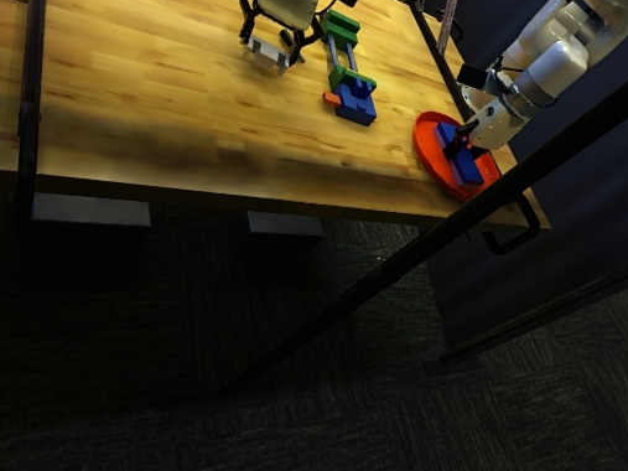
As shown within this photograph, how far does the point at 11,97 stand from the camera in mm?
585

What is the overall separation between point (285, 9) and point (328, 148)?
24.4 cm

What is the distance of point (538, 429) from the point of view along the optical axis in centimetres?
186.8

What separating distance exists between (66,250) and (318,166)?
0.84 meters

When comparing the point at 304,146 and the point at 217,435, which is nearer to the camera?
the point at 304,146

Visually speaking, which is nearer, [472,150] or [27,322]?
[472,150]

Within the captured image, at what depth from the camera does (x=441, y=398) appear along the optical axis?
1697 millimetres

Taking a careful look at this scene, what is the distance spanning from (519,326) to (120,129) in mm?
1332

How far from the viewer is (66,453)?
42.58 inches

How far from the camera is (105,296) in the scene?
4.234 feet

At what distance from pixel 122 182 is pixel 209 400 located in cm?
84.2

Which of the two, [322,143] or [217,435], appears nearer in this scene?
[322,143]

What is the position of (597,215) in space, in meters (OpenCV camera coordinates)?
(0.867, -0.063, 1.402)

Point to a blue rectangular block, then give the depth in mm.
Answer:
(462, 174), 988 mm

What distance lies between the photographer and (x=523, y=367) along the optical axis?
2.01 m

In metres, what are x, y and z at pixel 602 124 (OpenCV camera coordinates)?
(0.312, -0.120, 0.494)

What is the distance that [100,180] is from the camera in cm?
58.9

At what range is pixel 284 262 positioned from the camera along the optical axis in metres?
1.65
